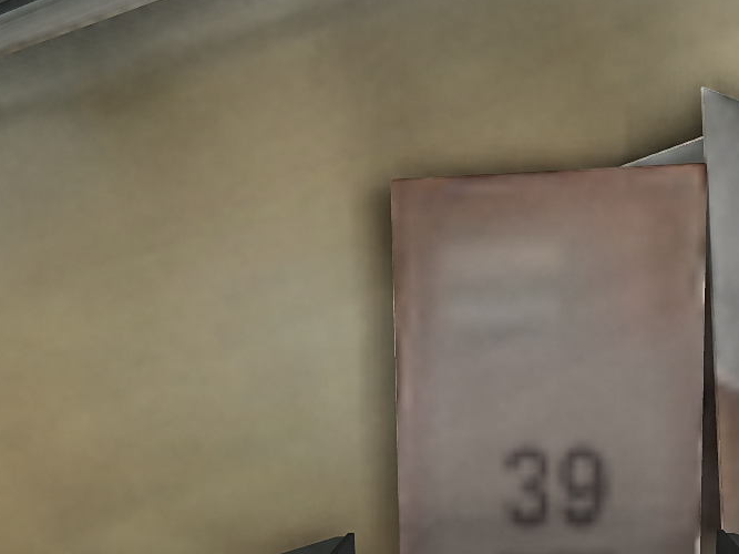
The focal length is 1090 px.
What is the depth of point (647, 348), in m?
0.110
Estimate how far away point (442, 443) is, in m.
0.112
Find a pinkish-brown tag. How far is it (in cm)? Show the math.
Position in the image: (505, 404)
Opposite edges: (395, 358), (703, 358)
Size in the image = 703 − 395 = 308 px
Real size ≈ 3.1 cm
Depth = focal length × real size / size in the image = 1090 × 3.1 / 308 = 11.0 cm
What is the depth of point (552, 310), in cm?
10.9
